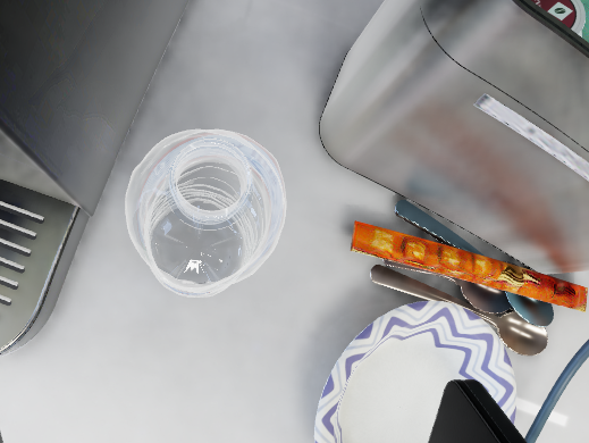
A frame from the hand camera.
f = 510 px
Given the clear plastic water bottle at (194, 222) and the spoon at (436, 230), return the one closer to the camera.
Of the two, the clear plastic water bottle at (194, 222) and the spoon at (436, 230), the one nearest the camera is the clear plastic water bottle.
Which is the more distant of point (354, 123) and the orange packet at (522, 281)?
Of point (354, 123) and the orange packet at (522, 281), the more remote from the camera is the orange packet at (522, 281).
How far does point (300, 212) lie from the point of view of this shot (cm)?
The depth of point (300, 212) is 35.0 cm.
I want to know how far point (322, 377) is from the camera. Use cm.
From the lens, point (322, 377) is about 33.4 cm away.
Relative to the camera, is point (547, 160) nearer than point (149, 124)? Write 1 for yes and 0 for no.
1
